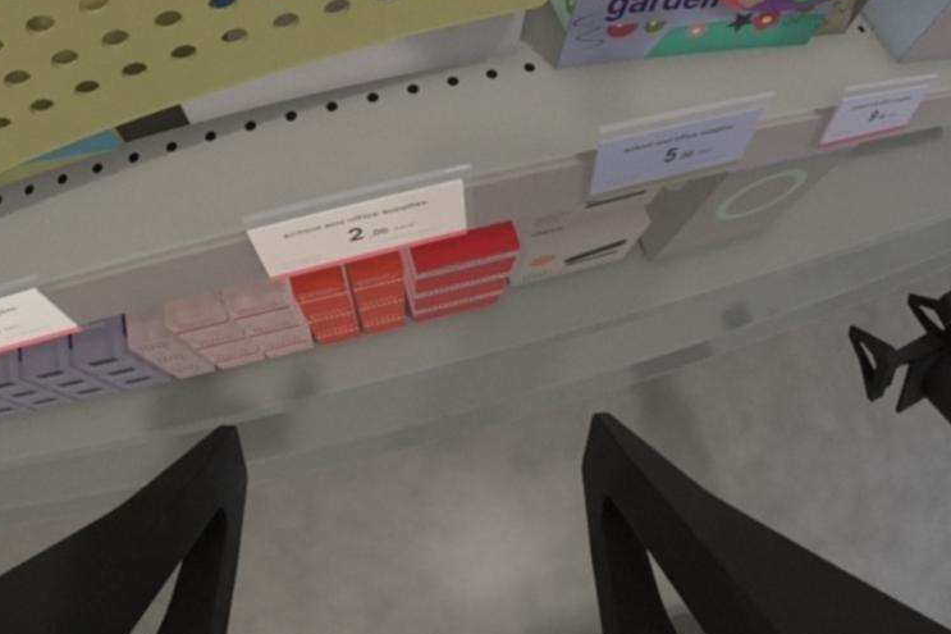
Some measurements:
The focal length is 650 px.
Input: Robot, how far are your fingertips from the green plastic basket at <145, 16>? I need it in cm. Round it. Number only.
Output: 13
Input: Between the spot at <33, 147> and the price label at <686, 150>, which lies closer to the gripper fingers?
Output: spot at <33, 147>
Input: What is the remaining forward travel for the fingers to reach the spot at <375, 100>? I need it in cm. Round it. Number only.
Output: 18
